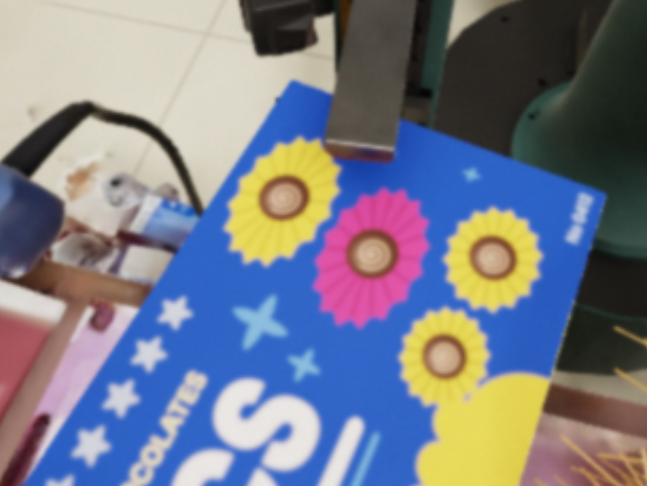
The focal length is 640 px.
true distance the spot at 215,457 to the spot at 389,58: 4.2 inches
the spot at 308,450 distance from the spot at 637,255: 25.4 inches
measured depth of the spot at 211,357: 6.0 inches
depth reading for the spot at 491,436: 5.6 inches
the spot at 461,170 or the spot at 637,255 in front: The spot at 461,170
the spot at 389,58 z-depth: 6.6 inches
